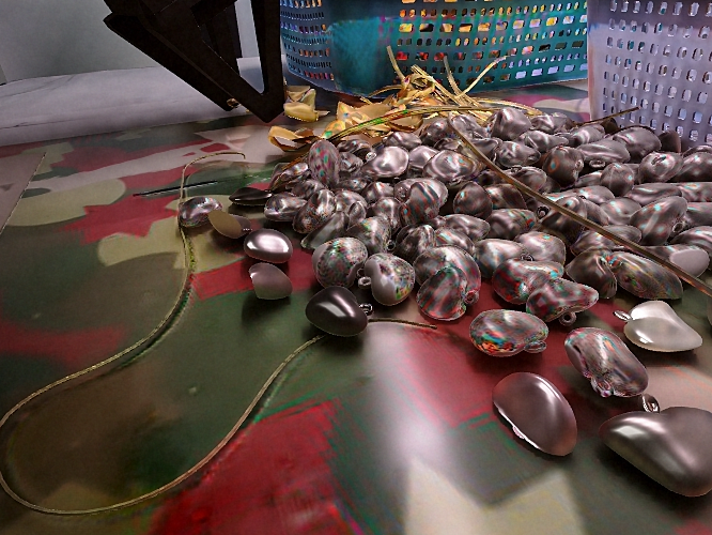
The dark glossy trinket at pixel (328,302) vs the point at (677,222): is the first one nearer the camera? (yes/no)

yes

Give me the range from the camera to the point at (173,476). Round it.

about 0.08 m

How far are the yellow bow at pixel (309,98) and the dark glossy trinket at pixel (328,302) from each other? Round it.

about 0.20 m

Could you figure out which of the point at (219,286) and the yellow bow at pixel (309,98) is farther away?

the yellow bow at pixel (309,98)

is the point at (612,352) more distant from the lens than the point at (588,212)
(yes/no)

no

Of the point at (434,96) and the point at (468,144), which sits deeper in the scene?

the point at (434,96)

